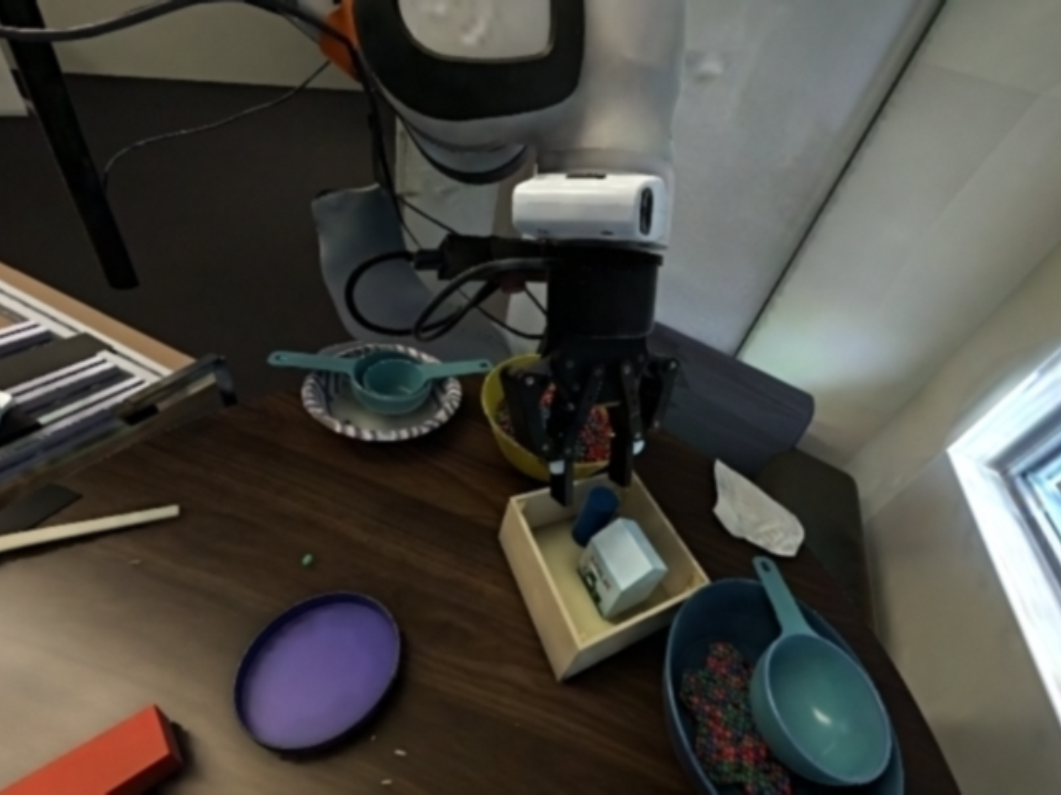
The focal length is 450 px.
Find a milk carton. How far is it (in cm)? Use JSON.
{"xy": [604, 572], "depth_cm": 36.5}
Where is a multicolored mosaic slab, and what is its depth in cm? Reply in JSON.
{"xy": [707, 746], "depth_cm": 32.4}
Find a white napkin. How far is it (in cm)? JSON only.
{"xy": [736, 494], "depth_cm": 55.0}
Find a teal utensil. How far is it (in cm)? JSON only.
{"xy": [406, 385], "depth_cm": 51.0}
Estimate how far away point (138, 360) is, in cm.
68.8
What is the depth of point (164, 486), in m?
0.364
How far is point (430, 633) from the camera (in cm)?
34.0
